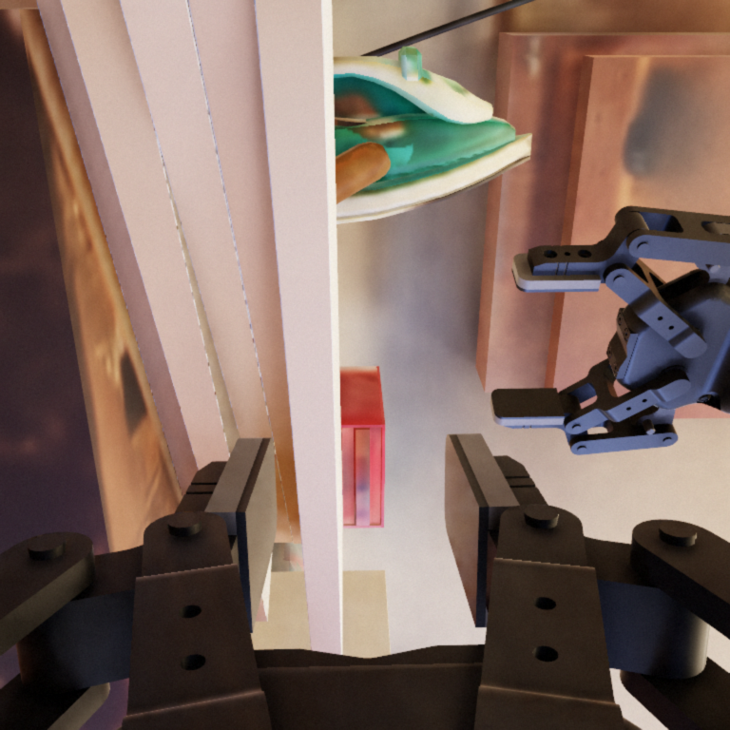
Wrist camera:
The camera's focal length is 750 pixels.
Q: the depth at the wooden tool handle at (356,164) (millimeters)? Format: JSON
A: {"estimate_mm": 599}
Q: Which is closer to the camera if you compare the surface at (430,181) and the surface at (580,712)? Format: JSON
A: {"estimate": "surface at (580,712)"}
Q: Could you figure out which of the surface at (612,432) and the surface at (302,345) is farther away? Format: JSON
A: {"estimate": "surface at (612,432)"}
